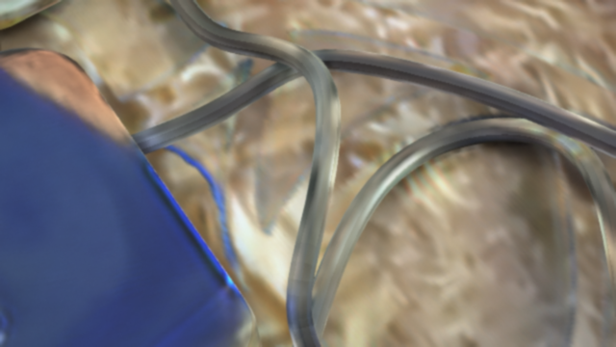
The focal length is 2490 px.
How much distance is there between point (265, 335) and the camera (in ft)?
2.531

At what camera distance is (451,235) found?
79.1 cm

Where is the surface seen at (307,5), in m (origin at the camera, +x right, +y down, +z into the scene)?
(0.000, -0.059, 0.882)

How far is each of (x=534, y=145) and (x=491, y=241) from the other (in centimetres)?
4.5

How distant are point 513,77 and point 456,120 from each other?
2.7 cm

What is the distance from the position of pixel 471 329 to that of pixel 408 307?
0.072 ft

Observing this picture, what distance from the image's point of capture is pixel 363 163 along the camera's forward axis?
82.0cm

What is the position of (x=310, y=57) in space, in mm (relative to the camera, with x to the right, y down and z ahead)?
(1, -37, 801)

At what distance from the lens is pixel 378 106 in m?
0.839

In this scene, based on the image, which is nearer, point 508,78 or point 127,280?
point 127,280

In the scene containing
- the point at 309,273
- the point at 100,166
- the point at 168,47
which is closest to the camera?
the point at 309,273

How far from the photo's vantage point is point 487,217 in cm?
79.5

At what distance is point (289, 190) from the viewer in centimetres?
81.6

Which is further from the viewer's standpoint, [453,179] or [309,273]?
[453,179]

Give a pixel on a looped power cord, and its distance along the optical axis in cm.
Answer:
(552,129), 79.1 cm

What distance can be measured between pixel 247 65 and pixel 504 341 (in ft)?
0.527

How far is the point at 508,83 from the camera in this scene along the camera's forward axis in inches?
32.99

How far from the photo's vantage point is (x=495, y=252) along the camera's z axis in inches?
30.84
